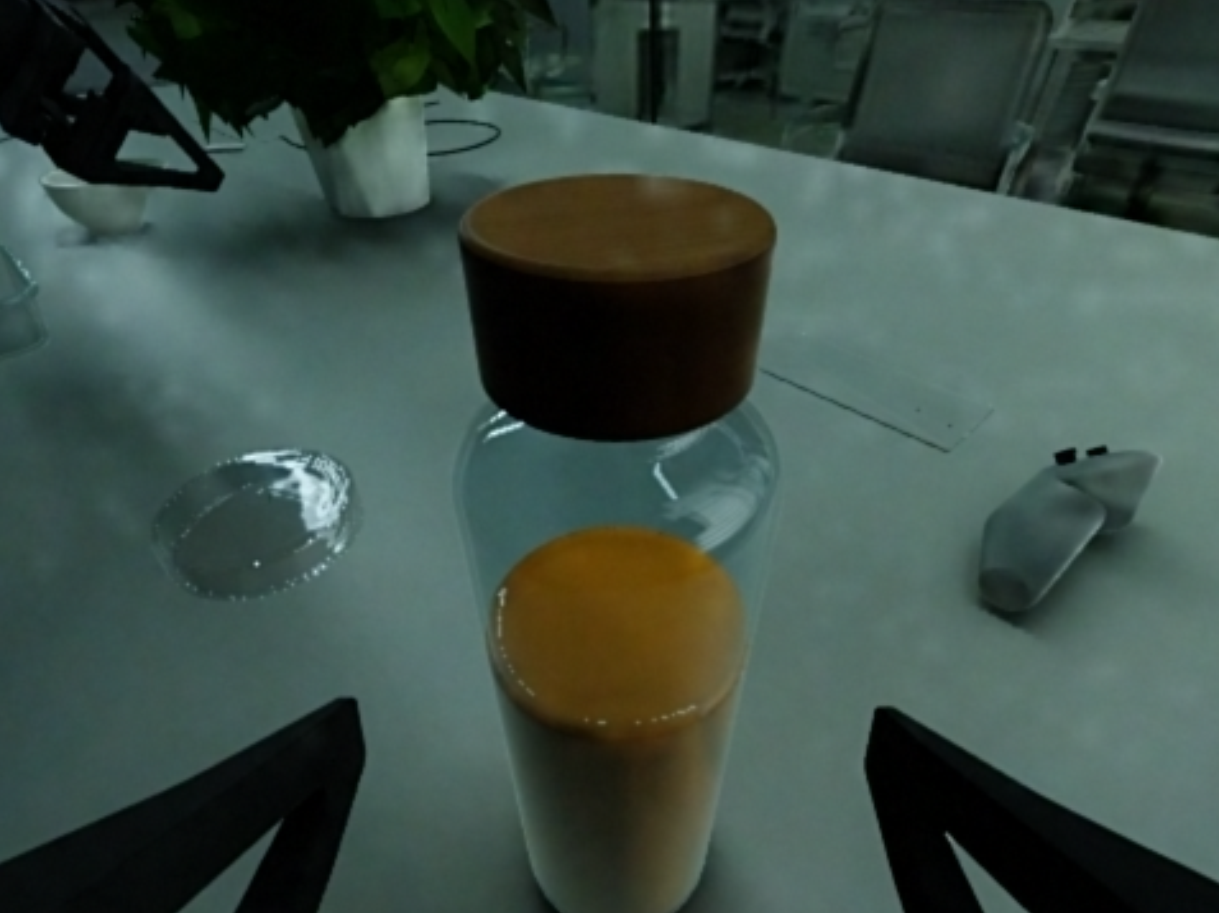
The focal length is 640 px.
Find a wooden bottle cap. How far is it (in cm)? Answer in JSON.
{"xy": [635, 295], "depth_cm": 8.1}
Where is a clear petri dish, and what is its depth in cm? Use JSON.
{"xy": [277, 535], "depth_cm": 33.4}
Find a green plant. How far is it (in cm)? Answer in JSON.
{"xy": [315, 34], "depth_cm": 58.1}
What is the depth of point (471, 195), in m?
0.880
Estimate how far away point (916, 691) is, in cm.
28.9
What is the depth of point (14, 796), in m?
0.254
